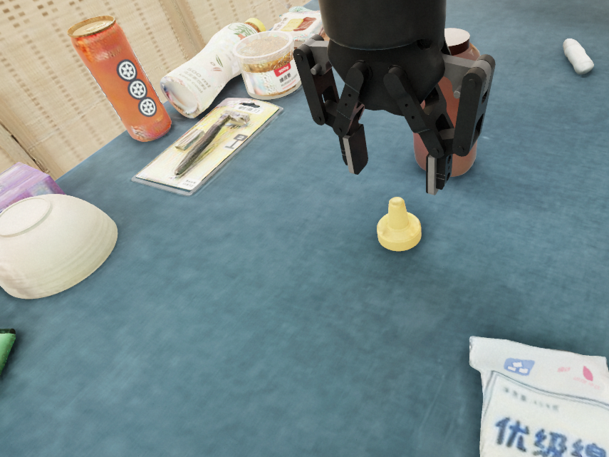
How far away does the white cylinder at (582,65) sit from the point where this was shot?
Roughly 543 mm
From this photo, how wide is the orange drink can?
Roughly 57 mm
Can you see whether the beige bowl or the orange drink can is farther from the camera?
The orange drink can
